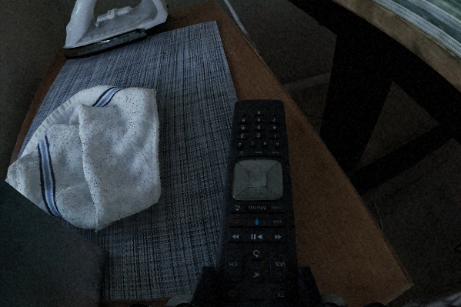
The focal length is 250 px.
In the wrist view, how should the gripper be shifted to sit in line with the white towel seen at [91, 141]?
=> left 165 millimetres, up 75 millimetres
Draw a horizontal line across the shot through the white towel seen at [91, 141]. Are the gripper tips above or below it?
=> below
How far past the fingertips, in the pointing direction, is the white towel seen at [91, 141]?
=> 84 millimetres
